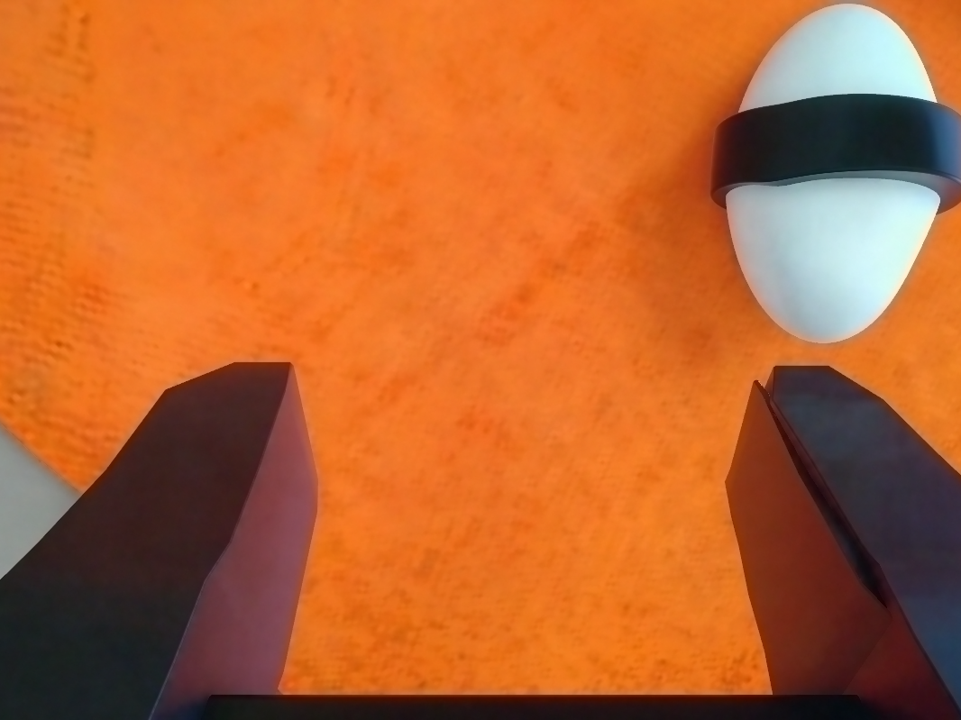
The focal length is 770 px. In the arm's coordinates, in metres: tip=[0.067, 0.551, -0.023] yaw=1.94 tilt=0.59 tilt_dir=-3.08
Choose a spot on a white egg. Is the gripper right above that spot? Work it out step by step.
White egg: pixel (837, 228)
Spot straight below the gripper: (456, 338)
Offset right in the image ~ 0.055 m
Offset up in the image ~ 0.021 m
Image right, in the arm's axes = (cos(yaw), sin(yaw)) = (cos(1.94), sin(1.94)) = (-0.361, 0.933)
Image up, in the arm's axes = (-sin(yaw), cos(yaw)) = (-0.933, -0.361)
Move = offset right * image right + offset up * image up = 0.055 * (-0.361, 0.933) + 0.021 * (-0.933, -0.361) = (-0.039, 0.044) m
Target = tip + move = (0.067, 0.551) + (-0.039, 0.044) = (0.028, 0.595) m
Length of the move = sqrt((-0.039)**2 + 0.044**2) = 0.059 m
Lined up (within 0.02 m)? 0.059 >= 0.02, so no
